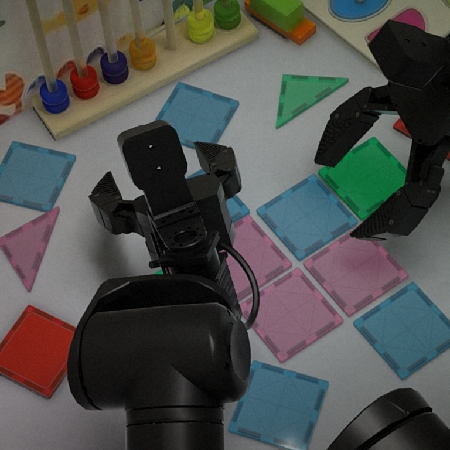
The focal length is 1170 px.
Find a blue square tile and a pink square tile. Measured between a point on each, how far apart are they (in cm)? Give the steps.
Blue square tile: pixel (277, 391), depth ~ 109.6 cm
Pink square tile: pixel (309, 311), depth ~ 114.0 cm
Gap across the image ~ 7.8 cm
Depth gap = 114.0 - 109.6 = 4.4 cm
Total distance = sqrt(gap across the image**2 + depth gap**2) = sqrt(7.8**2 + 4.4**2) = 9.0 cm
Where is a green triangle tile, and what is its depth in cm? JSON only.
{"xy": [307, 94], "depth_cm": 128.6}
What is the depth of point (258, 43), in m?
1.337
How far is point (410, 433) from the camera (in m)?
0.578
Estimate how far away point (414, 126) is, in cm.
105.3
